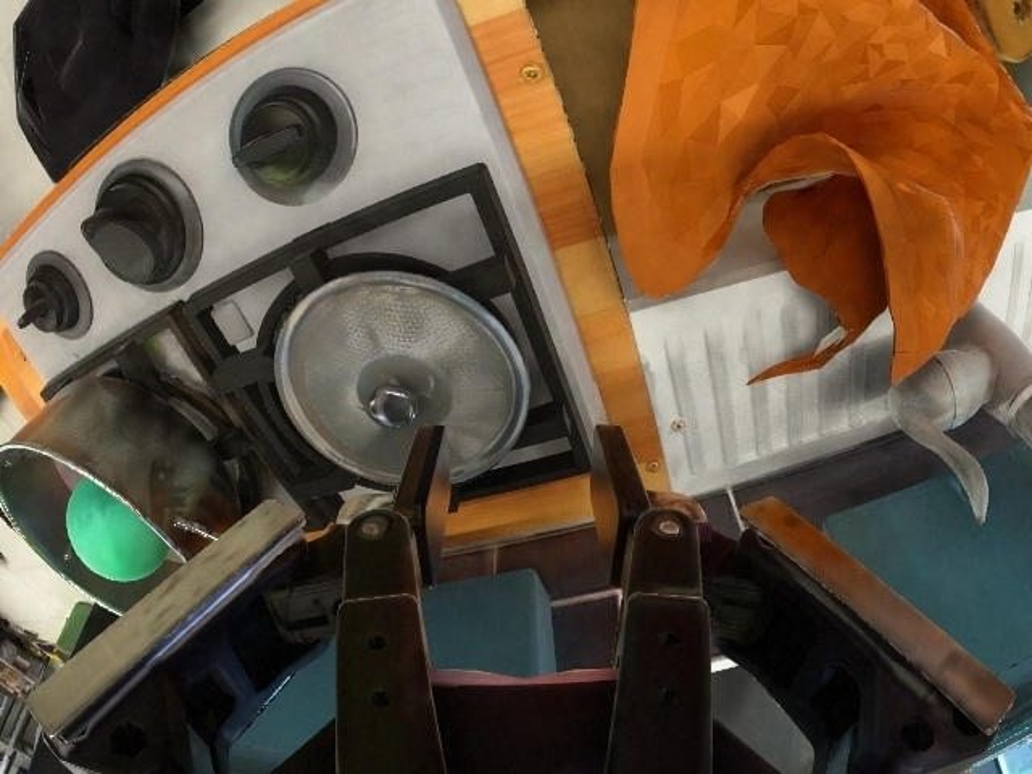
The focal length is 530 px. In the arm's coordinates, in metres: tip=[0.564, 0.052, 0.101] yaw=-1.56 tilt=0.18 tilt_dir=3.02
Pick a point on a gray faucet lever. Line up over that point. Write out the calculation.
Gray faucet lever: at (942, 379)
Spot straight below the gripper: (523, 325)
Offset right in the image ≈ 0.165 m
Offset up in the image ≈ 0.000 m
Image right, in the arm's axes = (cos(yaw), sin(yaw)) = (cos(-1.56), sin(-1.56)) = (0.011, -1.000)
Image up, in the arm's axes = (-sin(yaw), cos(yaw)) = (1.000, 0.011)
Move = offset right · image right + offset up · image up = 0.165 · (0.011, -1.000) + 0.000 · (1.000, 0.011) = (0.002, -0.165) m
Goal = tip + move = (0.564, 0.052) + (0.002, -0.165) = (0.566, -0.113) m
Distance to move = √(0.002² + (-0.165)²) = 0.165 m
Already lined up (within 0.02 m)? 0.165 ≥ 0.02, so no
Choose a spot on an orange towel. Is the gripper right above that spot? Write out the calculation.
Orange towel: at (752, 105)
Spot straight below the gripper: (523, 325)
Offset right in the image ≈ 0.072 m
Offset up in the image ≈ 0.083 m
Image right, in the arm's axes = (cos(yaw), sin(yaw)) = (cos(-1.56), sin(-1.56)) = (0.011, -1.000)
Image up, in the arm's axes = (-sin(yaw), cos(yaw)) = (1.000, 0.011)
Move = offset right · image right + offset up · image up = 0.072 · (0.011, -1.000) + 0.083 · (1.000, 0.011) = (0.084, -0.071) m
Goal = tip + move = (0.564, 0.052) + (0.084, -0.071) = (0.648, -0.019) m
Distance to move = √(0.084² + (-0.071)²) = 0.110 m
Lined up (within 0.02 m)? 0.110 ≥ 0.02, so no
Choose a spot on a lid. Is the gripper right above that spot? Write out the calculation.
Lid: at (332, 386)
Spot straight below the gripper: (523, 325)
Offset right in the image ≈ -0.072 m
Offset up in the image ≈ -0.019 m
Image right, in the arm's axes = (cos(yaw), sin(yaw)) = (cos(-1.56), sin(-1.56)) = (0.011, -1.000)
Image up, in the arm's axes = (-sin(yaw), cos(yaw)) = (1.000, 0.011)
Move = offset right · image right + offset up · image up = -0.072 · (0.011, -1.000) + (-0.019) · (1.000, 0.011) = (-0.020, 0.072) m
Goal = tip + move = (0.564, 0.052) + (-0.020, 0.072) = (0.544, 0.124) m
Distance to move = √((-0.020)² + 0.072²) = 0.075 m
Lined up (within 0.02 m)? 0.075 ≥ 0.02, so no
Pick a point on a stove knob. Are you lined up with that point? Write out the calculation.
Stove knob: at (136, 241)
Spot straight below the gripper: (523, 325)
Offset right in the image ≈ -0.147 m
Offset up in the image ≈ 0.045 m
Image right, in the arm's axes = (cos(yaw), sin(yaw)) = (cos(-1.56), sin(-1.56)) = (0.011, -1.000)
Image up, in the arm's axes = (-sin(yaw), cos(yaw)) = (1.000, 0.011)
Move = offset right · image right + offset up · image up = -0.147 · (0.011, -1.000) + 0.045 · (1.000, 0.011) = (0.043, 0.147) m
Goal = tip + move = (0.564, 0.052) + (0.043, 0.147) = (0.607, 0.199) m
Distance to move = √(0.043² + 0.147²) = 0.153 m
Lined up (within 0.02 m)? 0.153 ≥ 0.02, so no
